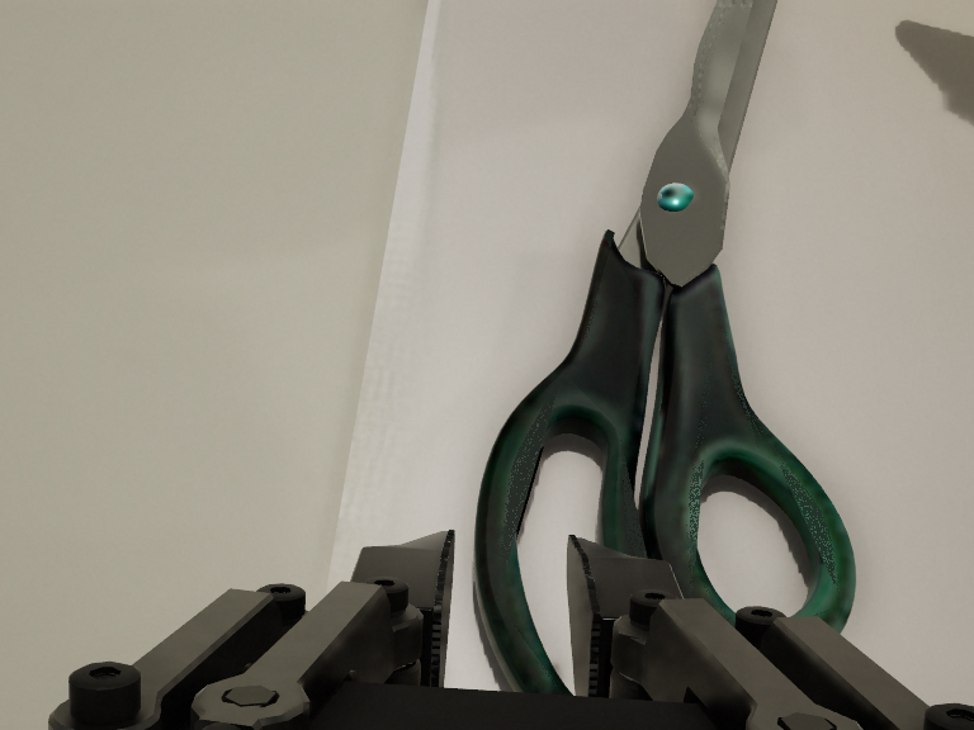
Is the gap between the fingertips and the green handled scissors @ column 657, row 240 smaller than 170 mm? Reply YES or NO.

YES

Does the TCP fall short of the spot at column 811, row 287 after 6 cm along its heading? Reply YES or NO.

YES

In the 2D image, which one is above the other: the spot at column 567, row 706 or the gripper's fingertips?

The gripper's fingertips

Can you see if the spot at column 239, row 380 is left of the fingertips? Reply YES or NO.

YES

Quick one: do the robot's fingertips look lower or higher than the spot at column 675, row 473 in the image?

Lower

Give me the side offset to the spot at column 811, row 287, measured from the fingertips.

Right by 6.8 cm

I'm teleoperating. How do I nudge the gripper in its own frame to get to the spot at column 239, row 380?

Left by 5.9 cm / up by 1.9 cm / forward by 6.1 cm

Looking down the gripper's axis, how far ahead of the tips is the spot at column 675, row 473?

Approximately 3.4 cm

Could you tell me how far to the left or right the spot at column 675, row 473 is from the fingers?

Right by 3.3 cm

